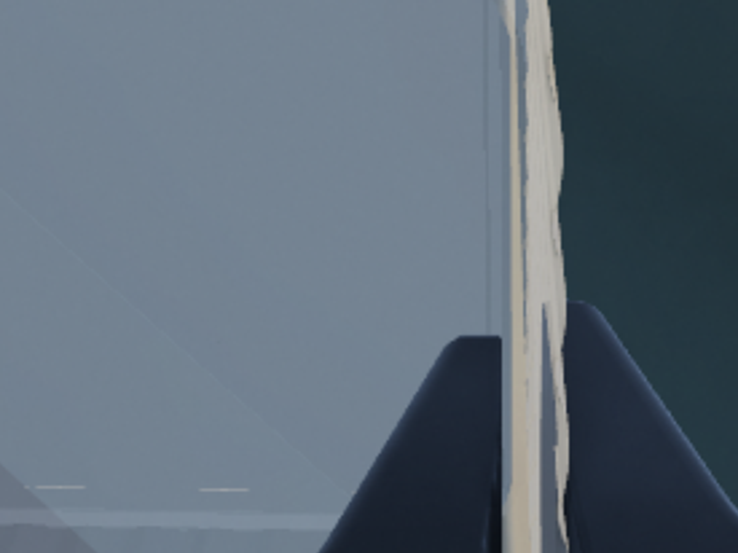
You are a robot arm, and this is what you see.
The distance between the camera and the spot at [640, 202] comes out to 120.5 centimeters.
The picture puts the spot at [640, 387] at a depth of 10.9 centimeters.
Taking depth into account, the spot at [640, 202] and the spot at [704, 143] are 6.4 centimeters apart.
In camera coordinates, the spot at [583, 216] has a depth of 119.4 centimeters.
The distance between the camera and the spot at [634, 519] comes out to 9.3 centimeters.
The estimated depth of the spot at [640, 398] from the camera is 10.7 centimeters.
